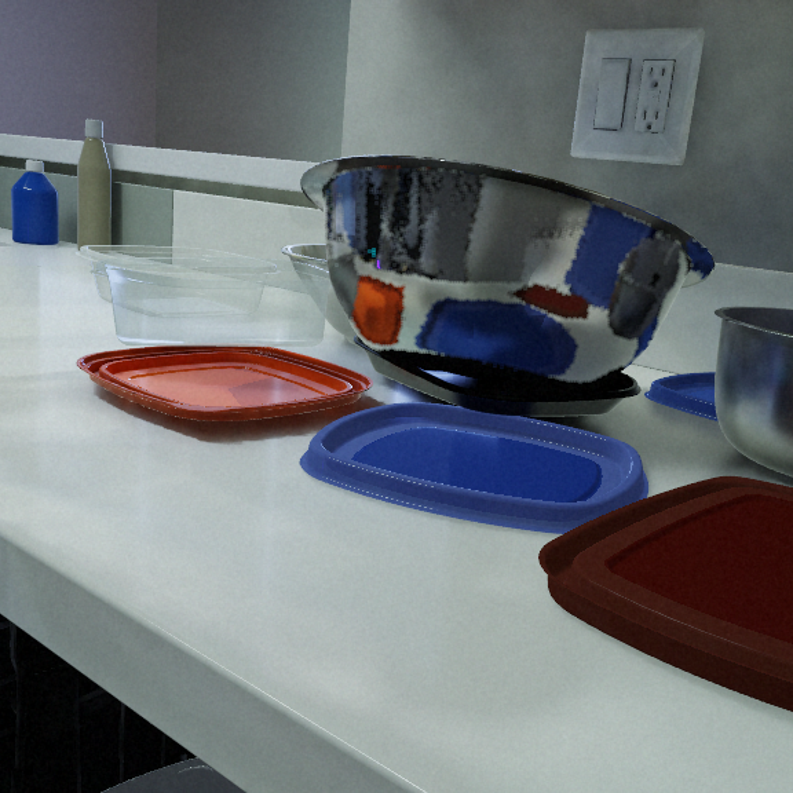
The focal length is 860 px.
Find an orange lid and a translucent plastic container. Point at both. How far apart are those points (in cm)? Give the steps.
Orange lid: at (168, 373), depth ≈ 60.9 cm
Translucent plastic container: at (163, 291), depth ≈ 56.8 cm
Difference across the image ≈ 5.5 cm
Depth difference = 60.9 - 56.8 = 4.1 cm
Straight-line distance = sqrt(difference across the image^2 + depth difference^2) = sqrt(5.5^2 + 4.1^2) = 6.9 cm
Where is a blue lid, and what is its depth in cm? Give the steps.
Pixel: (566, 496)
Edges: (312, 438), (647, 494)
Span in pixels = sqrt((647 - 312)^2 + (494 - 438)^2) = 340 px
Physical span ≈ 18.3 cm
Depth = focal length * physical span / span in pixels = 860 * 18.3 / 340 = 46.3 cm
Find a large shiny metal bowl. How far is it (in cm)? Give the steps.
Pixel: (580, 318)
Edges: (325, 236), (667, 312)
Span in pixels = sqrt((667 - 325)^2 + (312 - 236)^2) = 350 px
Physical span ≈ 22.0 cm
Depth = focal length * physical span / span in pixels = 860 * 22.0 / 350 = 54.1 cm
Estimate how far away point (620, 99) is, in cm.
84.8
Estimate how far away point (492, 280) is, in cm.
48.1
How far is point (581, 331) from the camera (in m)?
0.504
